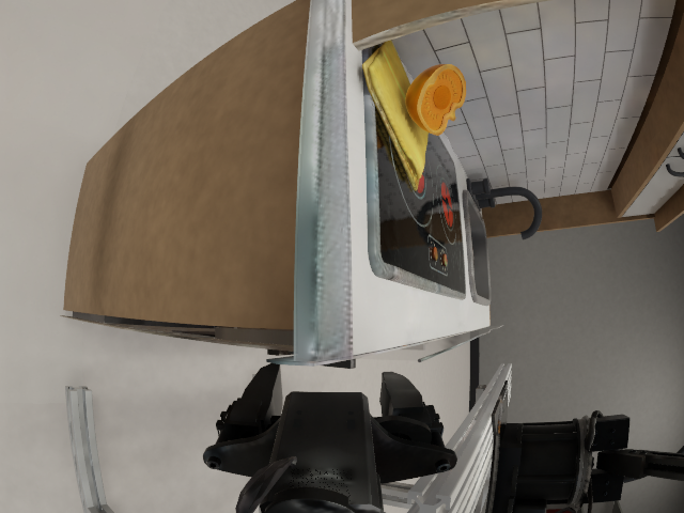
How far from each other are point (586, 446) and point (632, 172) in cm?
46.7

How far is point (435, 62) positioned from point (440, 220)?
166 millimetres

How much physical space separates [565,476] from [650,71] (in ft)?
1.454

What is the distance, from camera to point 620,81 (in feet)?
0.880

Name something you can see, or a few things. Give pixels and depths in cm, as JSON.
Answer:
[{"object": "yellow folded cloth", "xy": [387, 80], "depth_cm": 21.6}, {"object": "orange halved toy", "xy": [449, 90], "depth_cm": 23.4}]

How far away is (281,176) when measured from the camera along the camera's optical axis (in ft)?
0.626

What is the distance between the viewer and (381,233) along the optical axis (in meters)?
0.193

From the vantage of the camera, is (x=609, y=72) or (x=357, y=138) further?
(x=609, y=72)

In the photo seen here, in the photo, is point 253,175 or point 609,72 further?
point 609,72

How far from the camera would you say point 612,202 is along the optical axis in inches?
22.16

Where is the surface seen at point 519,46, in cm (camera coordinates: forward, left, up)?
(26.1, -17.7, 20.9)

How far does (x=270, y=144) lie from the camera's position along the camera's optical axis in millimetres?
201

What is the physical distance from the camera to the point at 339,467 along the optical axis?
0.074 metres

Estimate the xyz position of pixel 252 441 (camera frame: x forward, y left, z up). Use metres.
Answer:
(0.109, 0.033, -0.068)

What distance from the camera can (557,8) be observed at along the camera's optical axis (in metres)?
0.201

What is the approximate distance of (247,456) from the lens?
11.1 cm

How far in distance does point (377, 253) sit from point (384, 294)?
28 millimetres

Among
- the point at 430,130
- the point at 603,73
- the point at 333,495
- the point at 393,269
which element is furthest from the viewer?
the point at 603,73
